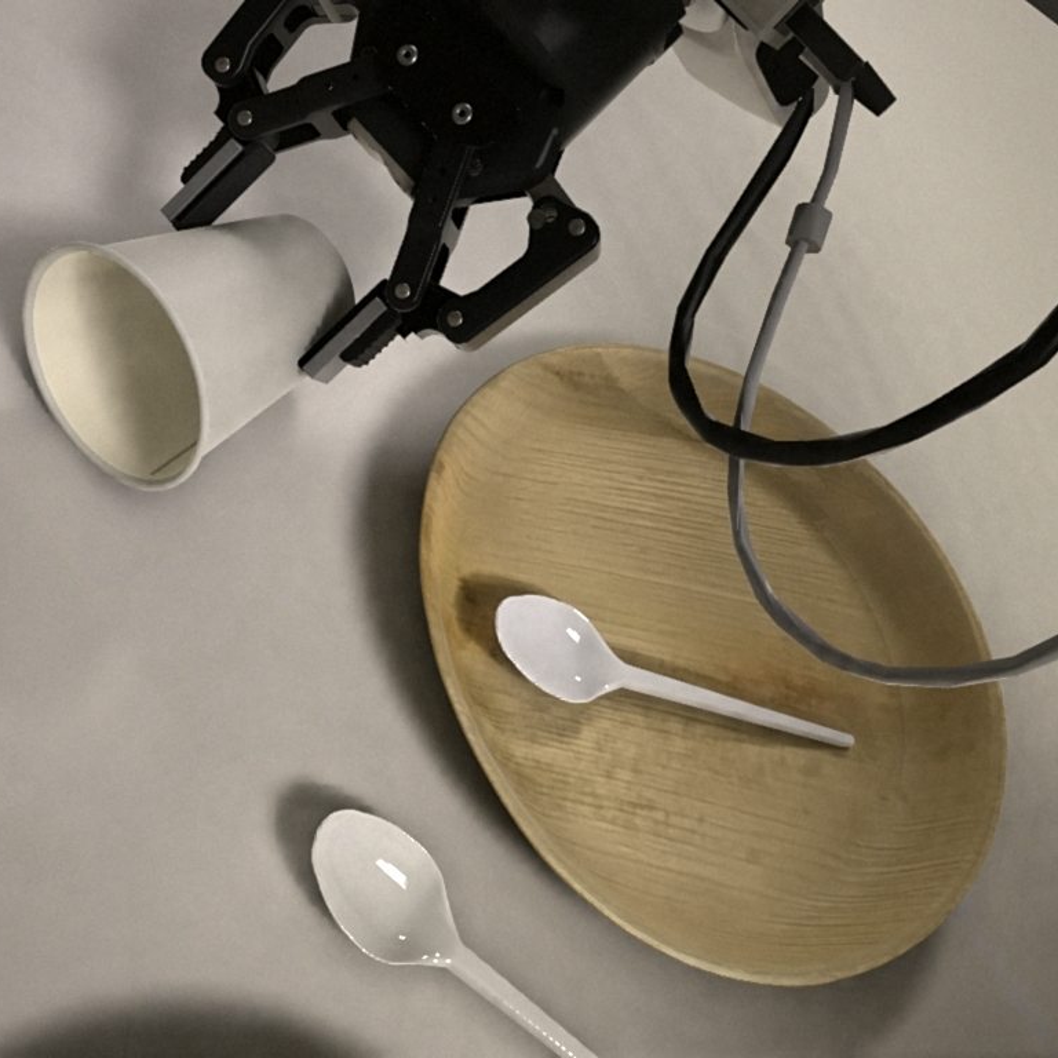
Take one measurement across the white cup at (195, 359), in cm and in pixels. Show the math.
Physical size ~ 7.1 cm
Endpoints: (177, 231), (208, 452)
Apparent size = sqrt((208 - 177)**2 + (452 - 231)**2) = 223 px
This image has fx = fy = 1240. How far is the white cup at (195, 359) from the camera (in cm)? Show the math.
Distance = focal length * physical size / apparent size = 1240 * 7.1 / 223 = 39.5 cm
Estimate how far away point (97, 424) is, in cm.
41.8
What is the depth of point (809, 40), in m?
0.309
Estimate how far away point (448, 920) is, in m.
0.383
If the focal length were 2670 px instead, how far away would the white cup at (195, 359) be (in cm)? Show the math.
Distance = focal length * physical size / apparent size = 2670 * 7.1 / 223 = 85.0 cm
